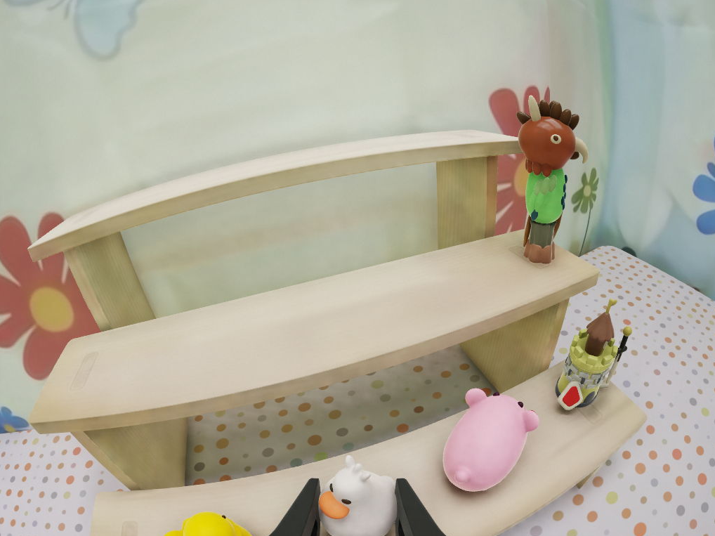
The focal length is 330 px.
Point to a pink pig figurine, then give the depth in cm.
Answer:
[470, 456], 10.3 cm

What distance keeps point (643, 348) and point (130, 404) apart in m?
0.37

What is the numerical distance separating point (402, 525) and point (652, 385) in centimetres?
25.0

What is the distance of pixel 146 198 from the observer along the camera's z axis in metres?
0.15

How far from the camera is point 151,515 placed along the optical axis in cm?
10.7

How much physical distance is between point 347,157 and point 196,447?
0.22 meters

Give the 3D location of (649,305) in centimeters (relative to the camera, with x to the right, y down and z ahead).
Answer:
(32.0, 4.1, 26.4)

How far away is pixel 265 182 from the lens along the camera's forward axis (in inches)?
5.70

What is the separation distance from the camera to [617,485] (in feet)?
0.42

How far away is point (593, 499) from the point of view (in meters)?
0.13

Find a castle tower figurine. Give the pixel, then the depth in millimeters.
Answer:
(588, 350), 132 millimeters

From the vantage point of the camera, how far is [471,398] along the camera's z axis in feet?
0.41

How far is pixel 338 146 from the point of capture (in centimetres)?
19.5

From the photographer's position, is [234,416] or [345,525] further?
[234,416]

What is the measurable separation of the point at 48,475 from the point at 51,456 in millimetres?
21

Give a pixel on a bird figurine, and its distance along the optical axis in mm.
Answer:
[539, 130], 129 mm

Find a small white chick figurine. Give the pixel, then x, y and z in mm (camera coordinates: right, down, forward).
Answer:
(357, 513), at (0, 74, 81)

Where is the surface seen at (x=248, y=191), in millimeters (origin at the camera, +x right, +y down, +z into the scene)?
(-50, -35, 144)

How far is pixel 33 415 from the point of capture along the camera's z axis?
3.51 inches

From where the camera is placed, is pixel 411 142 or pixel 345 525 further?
pixel 411 142

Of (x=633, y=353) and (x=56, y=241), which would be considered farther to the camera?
(x=633, y=353)
